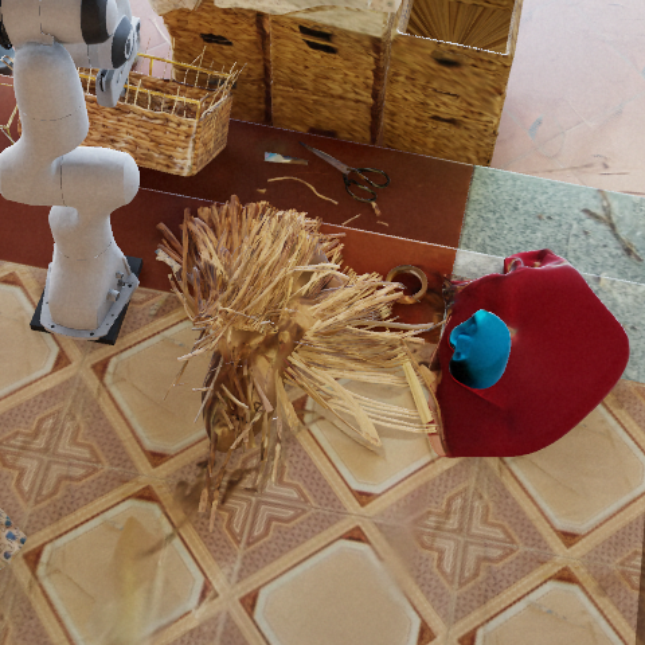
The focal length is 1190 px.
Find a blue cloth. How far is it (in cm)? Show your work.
Position in the image: (476, 346)
Edges: (479, 310), (479, 389)
Apparent size = 389 - 310 = 79 px
Real size ~ 16.0 cm
Distance = focal length * real size / apparent size = 1190 * 16.0 / 79 = 241.0 cm
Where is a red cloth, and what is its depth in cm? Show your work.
Position in the image: (581, 368)
Edges: (432, 353), (630, 353)
Apparent size = 630 - 432 = 198 px
Real size ~ 40.3 cm
Distance = focal length * real size / apparent size = 1190 * 40.3 / 198 = 242.2 cm
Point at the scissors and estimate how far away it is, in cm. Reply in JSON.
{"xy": [324, 156], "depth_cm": 286.7}
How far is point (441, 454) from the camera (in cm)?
234.6
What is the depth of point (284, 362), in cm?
235.8
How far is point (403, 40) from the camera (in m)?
2.724
